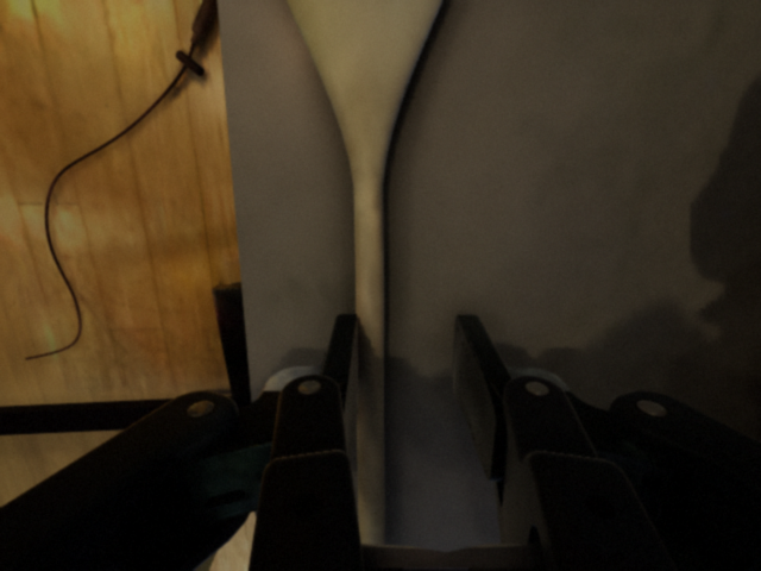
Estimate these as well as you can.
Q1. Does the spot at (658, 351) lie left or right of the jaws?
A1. Right

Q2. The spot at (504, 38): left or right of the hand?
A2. Right

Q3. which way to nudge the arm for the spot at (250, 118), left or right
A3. Left

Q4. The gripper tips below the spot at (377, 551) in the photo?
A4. No

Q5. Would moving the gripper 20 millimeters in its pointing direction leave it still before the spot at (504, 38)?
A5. No

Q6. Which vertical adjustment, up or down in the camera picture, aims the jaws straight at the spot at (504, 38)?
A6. Up

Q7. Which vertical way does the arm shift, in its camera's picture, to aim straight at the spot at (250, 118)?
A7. Up

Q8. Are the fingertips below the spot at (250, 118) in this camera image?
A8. Yes

